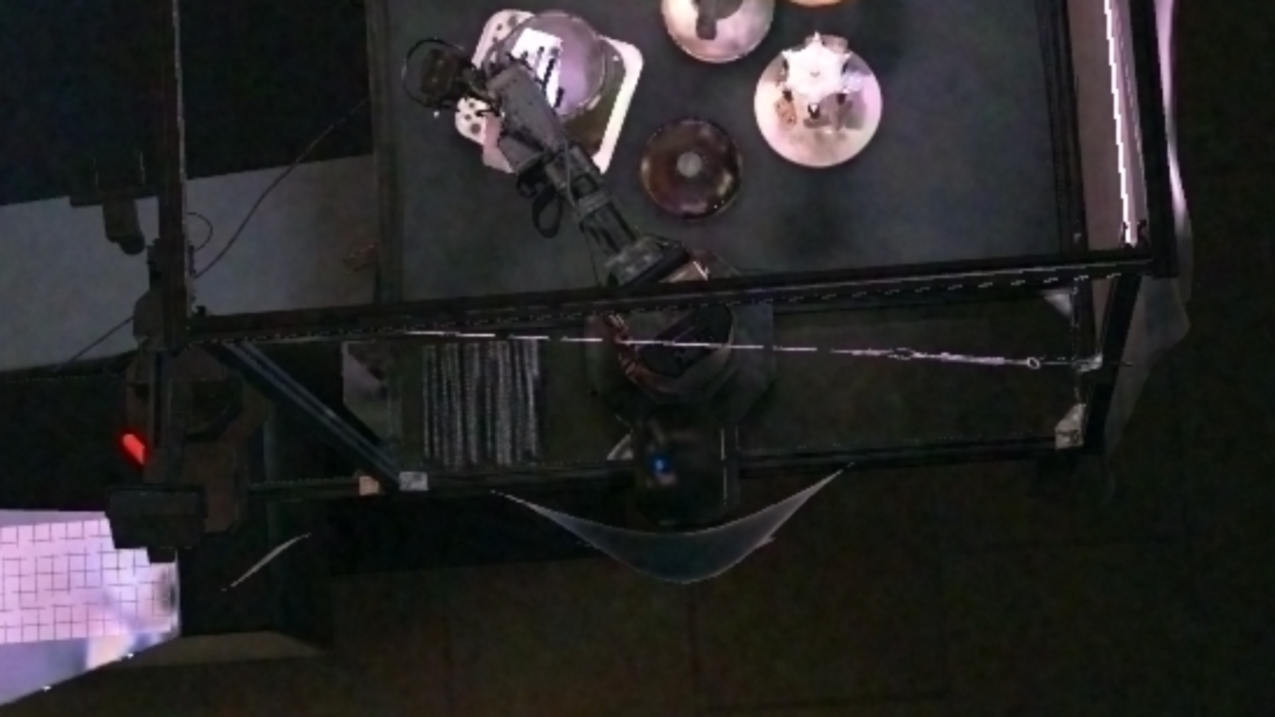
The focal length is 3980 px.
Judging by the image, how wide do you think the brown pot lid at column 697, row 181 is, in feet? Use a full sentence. The width of the brown pot lid at column 697, row 181 is about 0.4 ft.
